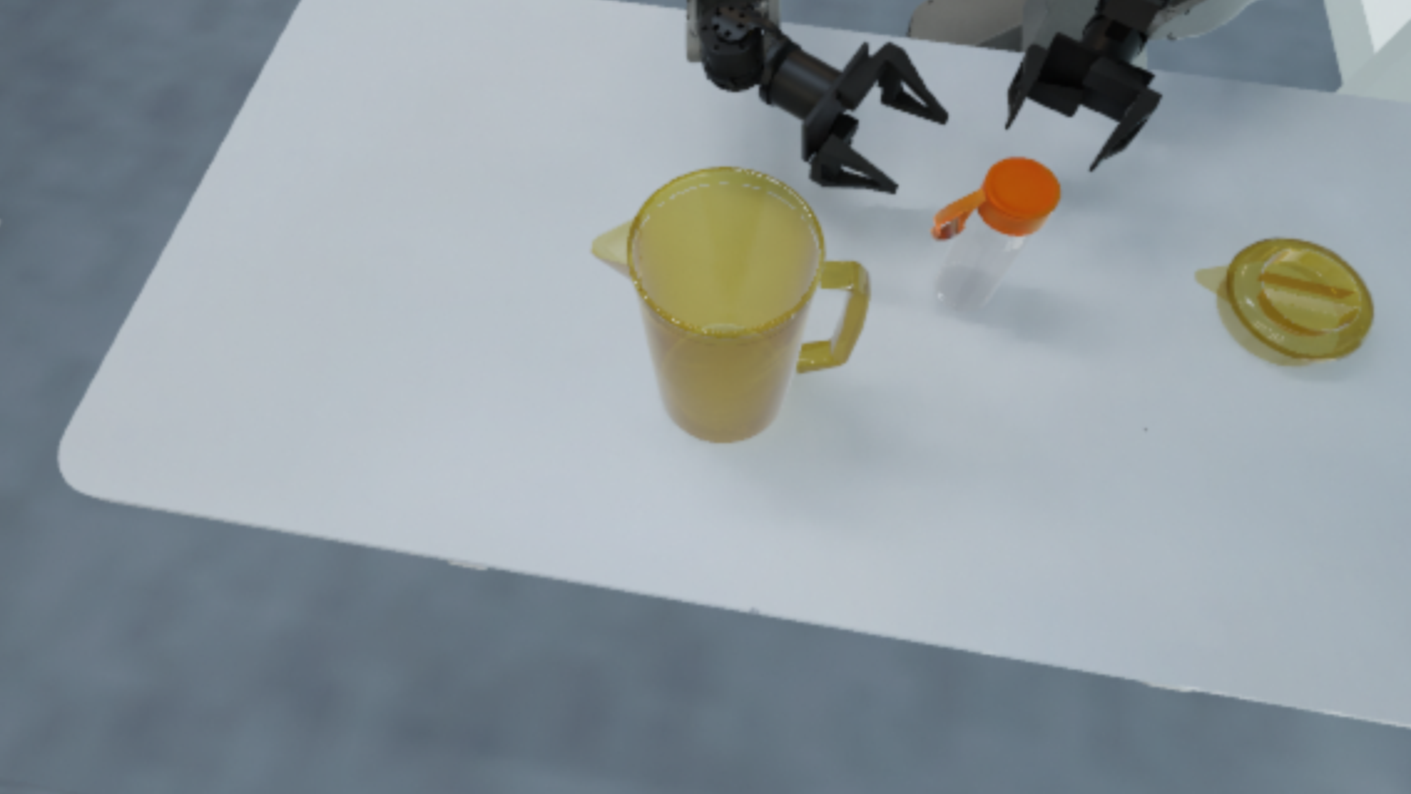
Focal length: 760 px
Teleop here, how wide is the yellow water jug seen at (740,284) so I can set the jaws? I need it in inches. Approx. 7.1 inches.
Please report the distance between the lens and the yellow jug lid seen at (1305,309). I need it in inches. Approx. 32.0 inches.
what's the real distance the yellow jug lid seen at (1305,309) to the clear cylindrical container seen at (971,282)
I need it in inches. Approx. 14.5 inches.
